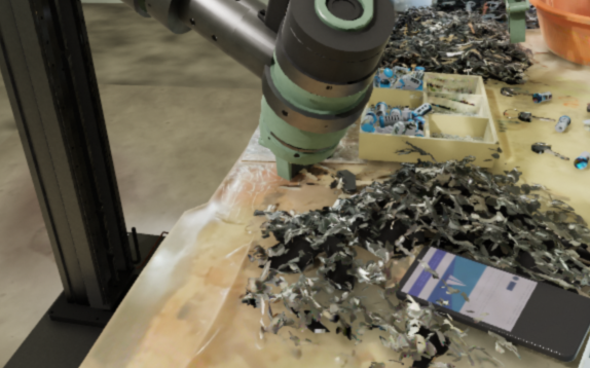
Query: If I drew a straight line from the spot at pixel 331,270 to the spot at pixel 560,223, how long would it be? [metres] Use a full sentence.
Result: The distance of the spot at pixel 331,270 from the spot at pixel 560,223 is about 0.272m.
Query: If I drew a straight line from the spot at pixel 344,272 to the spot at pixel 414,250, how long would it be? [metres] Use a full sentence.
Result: The distance of the spot at pixel 344,272 from the spot at pixel 414,250 is about 0.085m.
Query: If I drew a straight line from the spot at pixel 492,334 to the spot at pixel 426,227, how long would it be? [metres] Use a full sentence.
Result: The distance of the spot at pixel 492,334 from the spot at pixel 426,227 is about 0.141m.
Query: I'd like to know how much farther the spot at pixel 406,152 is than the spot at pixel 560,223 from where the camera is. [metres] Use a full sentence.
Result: The range offset of the spot at pixel 406,152 beyond the spot at pixel 560,223 is 0.115m.
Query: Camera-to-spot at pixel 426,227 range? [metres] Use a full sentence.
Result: Seen from the camera, the spot at pixel 426,227 lies at a depth of 0.625m.
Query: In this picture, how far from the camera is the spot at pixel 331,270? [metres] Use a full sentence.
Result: The distance from the camera to the spot at pixel 331,270 is 0.607m.
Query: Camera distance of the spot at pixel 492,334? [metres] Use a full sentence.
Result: The camera sees the spot at pixel 492,334 at a depth of 0.519m.
